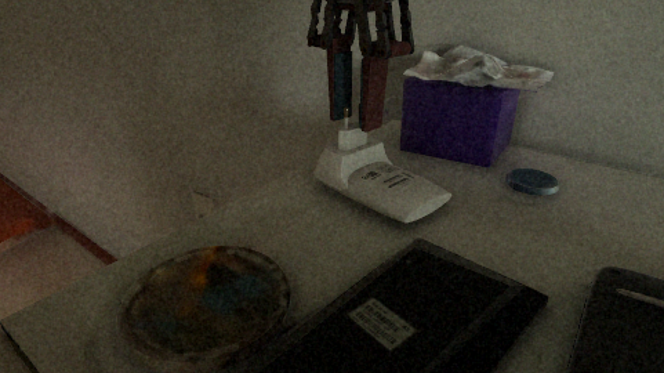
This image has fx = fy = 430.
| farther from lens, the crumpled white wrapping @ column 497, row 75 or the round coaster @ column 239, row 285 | The crumpled white wrapping |
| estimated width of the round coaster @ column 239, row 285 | 10 cm |
